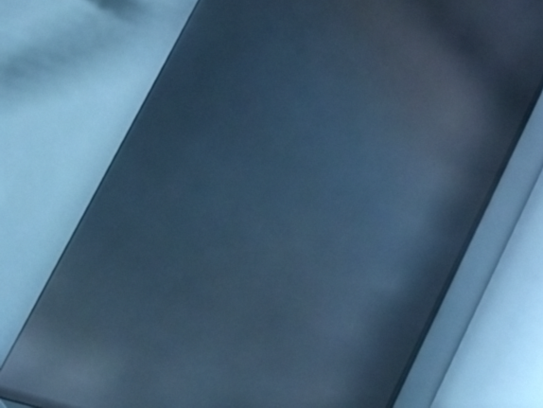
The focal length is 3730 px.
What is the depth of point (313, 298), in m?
0.577
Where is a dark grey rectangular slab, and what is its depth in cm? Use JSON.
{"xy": [330, 129], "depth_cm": 59.3}
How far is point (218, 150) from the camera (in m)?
0.590
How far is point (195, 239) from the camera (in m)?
0.582
